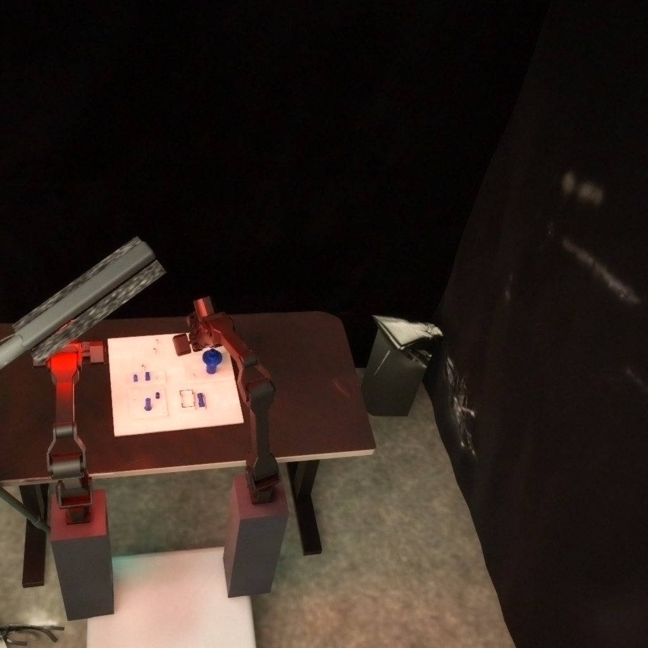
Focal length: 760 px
**Tell me the distance between the spot at pixel x=204, y=600 and the spot at pixel x=75, y=365. Answer in m. No need to be exact.**
1.0

**Tell me the distance between the spot at pixel x=238, y=370 and the bin at x=391, y=398. Answer in m. No need to be exact.**
1.0

**Tell me the distance between the spot at pixel x=397, y=635 and the spot at pixel x=383, y=533. Answer in m. No need to be exact.**
0.4

**Tell me the distance between the spot at pixel x=410, y=542 and the spot at pixel x=350, y=635. Answer in m. No need to be exact.**
0.5

